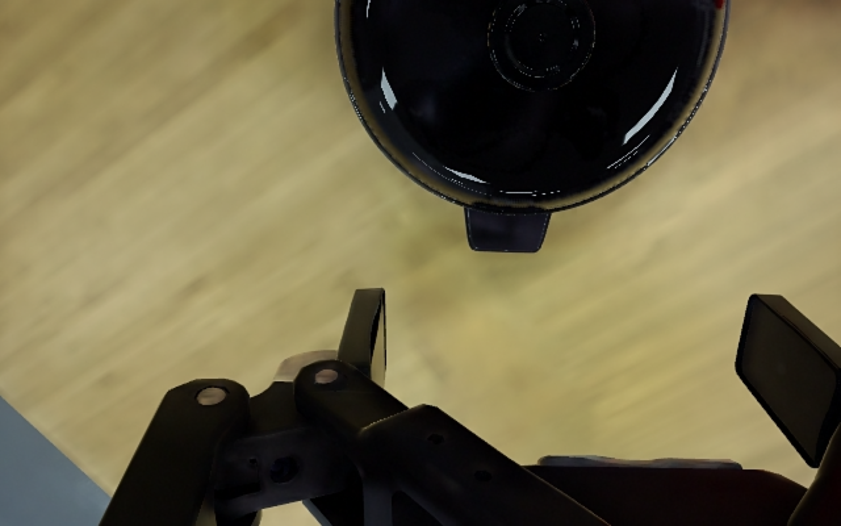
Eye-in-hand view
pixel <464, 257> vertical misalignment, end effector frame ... Down by 0.042 m
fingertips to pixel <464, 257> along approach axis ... 0.133 m
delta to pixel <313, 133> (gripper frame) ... Left by 0.086 m, up by 0.017 m and forward by 0.132 m
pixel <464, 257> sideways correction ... Left by 0.018 m
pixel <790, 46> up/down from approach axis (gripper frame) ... Up by 0.054 m
